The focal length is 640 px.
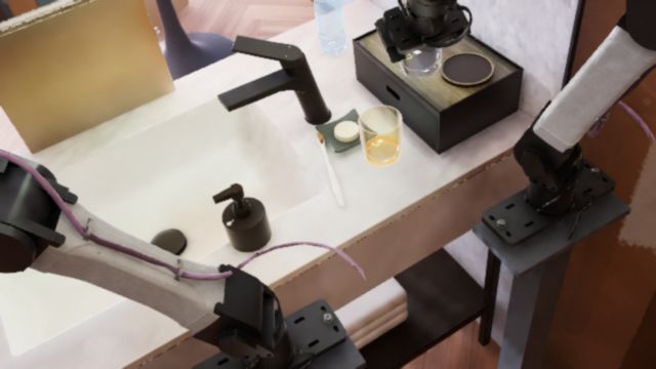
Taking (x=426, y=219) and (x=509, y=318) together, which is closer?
(x=426, y=219)

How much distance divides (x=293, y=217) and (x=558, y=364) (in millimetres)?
879

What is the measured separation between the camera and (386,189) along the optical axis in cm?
104.6

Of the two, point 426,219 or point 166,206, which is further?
point 166,206

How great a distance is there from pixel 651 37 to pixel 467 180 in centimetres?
46.8

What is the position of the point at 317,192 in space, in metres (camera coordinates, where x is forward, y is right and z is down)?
(1.128, -0.019, 0.014)

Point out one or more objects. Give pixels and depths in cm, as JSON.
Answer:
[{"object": "black soap dispenser", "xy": [256, 226], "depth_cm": 95.3}, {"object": "black faucet lever", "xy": [290, 56], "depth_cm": 106.0}, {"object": "amber glass", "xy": [377, 138], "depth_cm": 102.7}, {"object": "clear water bottle", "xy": [335, 16], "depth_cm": 124.1}, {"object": "round coaster", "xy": [480, 71], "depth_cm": 107.7}]

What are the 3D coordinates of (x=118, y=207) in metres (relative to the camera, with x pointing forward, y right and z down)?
(1.249, -0.411, 0.045)

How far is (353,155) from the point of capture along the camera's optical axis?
3.637 feet

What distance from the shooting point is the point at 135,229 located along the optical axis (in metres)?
1.226

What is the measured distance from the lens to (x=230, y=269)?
2.377 ft

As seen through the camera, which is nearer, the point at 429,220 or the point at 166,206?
the point at 429,220

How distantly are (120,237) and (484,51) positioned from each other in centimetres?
73.7

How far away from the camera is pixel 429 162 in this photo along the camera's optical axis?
1.076m

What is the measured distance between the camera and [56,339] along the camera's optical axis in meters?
0.922

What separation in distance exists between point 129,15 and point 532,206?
2.517 feet

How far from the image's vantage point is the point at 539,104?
1.085m

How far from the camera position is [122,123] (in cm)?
124.2
